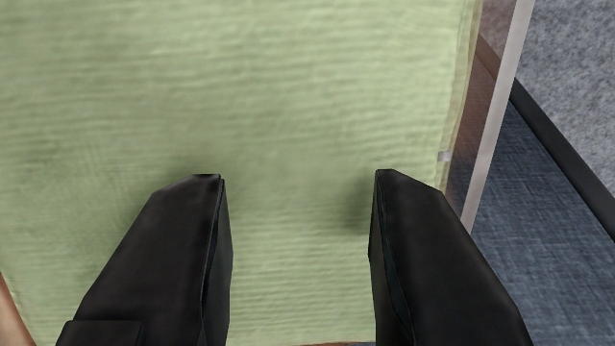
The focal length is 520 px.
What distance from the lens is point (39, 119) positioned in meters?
0.093

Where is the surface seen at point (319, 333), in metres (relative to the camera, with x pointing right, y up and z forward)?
(0.003, -0.041, 0.134)

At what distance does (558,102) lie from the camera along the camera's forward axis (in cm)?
80.9

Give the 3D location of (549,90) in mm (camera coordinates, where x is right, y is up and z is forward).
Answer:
(367, 125, 796)

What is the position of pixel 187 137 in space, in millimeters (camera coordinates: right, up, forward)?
(-22, 6, 95)

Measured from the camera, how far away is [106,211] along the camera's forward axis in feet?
0.337

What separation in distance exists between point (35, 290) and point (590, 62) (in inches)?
32.70

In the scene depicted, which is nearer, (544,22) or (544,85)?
(544,22)

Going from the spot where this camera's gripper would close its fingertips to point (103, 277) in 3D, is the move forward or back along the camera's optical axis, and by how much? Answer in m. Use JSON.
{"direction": "back", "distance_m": 0.028}

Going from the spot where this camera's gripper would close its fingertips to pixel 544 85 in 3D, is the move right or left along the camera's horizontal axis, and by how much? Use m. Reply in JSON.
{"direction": "right", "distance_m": 0.358}

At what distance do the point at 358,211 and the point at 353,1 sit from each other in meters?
0.043

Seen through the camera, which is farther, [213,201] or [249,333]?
[249,333]

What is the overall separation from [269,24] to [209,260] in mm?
39

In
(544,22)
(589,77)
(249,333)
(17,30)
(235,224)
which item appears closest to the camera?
(17,30)

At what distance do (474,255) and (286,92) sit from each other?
4.1cm

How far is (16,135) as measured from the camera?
0.311ft

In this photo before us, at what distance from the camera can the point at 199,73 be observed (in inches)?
3.43

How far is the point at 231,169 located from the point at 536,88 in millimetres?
791

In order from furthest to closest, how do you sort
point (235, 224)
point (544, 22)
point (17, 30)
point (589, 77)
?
point (589, 77) → point (544, 22) → point (235, 224) → point (17, 30)

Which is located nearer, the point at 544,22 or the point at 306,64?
the point at 306,64

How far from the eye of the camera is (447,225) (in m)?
0.085

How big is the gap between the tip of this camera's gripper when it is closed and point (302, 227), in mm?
8

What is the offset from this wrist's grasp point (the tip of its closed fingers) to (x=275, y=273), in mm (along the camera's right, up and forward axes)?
(-6, -16, 16)

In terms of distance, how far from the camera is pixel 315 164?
102 millimetres

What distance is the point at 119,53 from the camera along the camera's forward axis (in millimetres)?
85

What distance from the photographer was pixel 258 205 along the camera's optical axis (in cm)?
10.7
